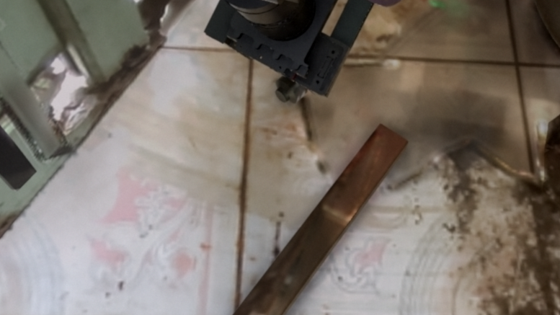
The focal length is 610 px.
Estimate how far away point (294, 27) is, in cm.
50.1
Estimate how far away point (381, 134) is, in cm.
62.3
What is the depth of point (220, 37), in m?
0.561
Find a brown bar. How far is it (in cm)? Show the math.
Location: (329, 229)
Endpoints: (303, 222), (335, 246)
Size in the image = sqrt((335 - 303)^2 + (246 - 222)^2) = 40 px
Physical size: about 3.8 cm
Distance from the camera = focal length * physical size / size in the image = 610 * 3.8 / 40 = 58.0 cm
